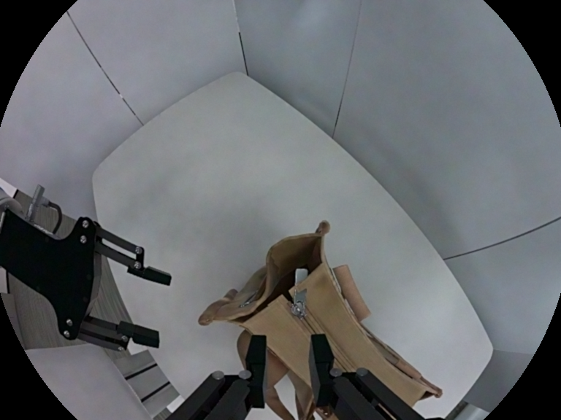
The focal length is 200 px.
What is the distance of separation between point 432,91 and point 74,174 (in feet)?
2.831

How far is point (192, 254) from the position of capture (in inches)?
13.77

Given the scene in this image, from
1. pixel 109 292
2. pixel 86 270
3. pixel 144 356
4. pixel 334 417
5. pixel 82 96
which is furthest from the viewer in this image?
pixel 109 292

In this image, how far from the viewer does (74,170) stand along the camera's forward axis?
37.2cm

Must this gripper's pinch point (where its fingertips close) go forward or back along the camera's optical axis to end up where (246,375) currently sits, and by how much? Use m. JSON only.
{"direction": "back", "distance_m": 0.026}

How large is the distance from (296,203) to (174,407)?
1.073 metres

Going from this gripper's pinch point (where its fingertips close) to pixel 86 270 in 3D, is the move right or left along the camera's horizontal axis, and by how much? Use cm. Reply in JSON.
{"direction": "left", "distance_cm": 12.8}

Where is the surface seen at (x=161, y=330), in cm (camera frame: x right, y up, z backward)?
(-23.2, -23.6, -29.6)

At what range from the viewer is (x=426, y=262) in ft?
1.058

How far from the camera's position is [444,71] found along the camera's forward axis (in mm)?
151

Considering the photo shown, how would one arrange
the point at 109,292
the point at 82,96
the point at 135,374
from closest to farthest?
the point at 82,96 → the point at 135,374 → the point at 109,292

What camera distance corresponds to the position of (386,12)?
5.98 inches

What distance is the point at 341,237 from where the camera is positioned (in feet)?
1.150

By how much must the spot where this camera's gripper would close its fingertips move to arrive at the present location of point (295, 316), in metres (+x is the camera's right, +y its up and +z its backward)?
(0.007, -0.010, -0.051)

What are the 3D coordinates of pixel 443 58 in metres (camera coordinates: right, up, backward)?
(0.203, 0.189, -0.140)

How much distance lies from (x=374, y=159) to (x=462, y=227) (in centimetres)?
23.5

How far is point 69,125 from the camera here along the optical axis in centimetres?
29.4

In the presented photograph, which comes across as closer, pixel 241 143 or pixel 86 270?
pixel 86 270

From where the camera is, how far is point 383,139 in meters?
0.339

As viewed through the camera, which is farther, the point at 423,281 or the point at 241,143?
the point at 241,143

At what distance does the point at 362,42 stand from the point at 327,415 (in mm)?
523

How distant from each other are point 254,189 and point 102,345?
0.348m

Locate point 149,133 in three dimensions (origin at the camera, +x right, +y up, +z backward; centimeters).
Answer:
(-38.3, 22.5, -47.3)

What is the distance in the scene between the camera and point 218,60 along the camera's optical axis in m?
0.497

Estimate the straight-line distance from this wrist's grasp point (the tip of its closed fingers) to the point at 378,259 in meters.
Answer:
0.306

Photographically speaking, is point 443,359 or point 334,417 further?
point 443,359

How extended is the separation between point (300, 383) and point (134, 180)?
544 mm
